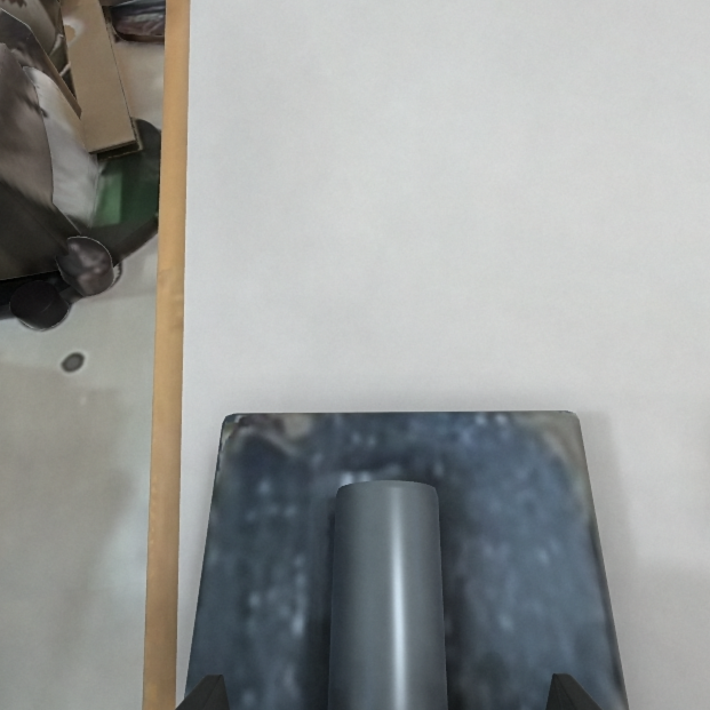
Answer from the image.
Question: Let me know the depth of the spot at pixel (x=240, y=138). (Unit: cm) Reply in plain English.
Answer: Its depth is about 24.5 cm.

Question: Give me the depth of the cardboard strip near (x=94, y=95). (Unit: cm) Reply in plain English.
Answer: Depth: 39.6 cm.

Question: From where this photo was taken, how far away is the spot at pixel (x=659, y=606), in cm? Reply in plain English.
Answer: Roughly 13.6 cm from the viewpoint.

Question: Along the viewing direction, how far away is the spot at pixel (x=689, y=576), in cm? Reply in plain English.
Answer: It's about 13.9 cm away.

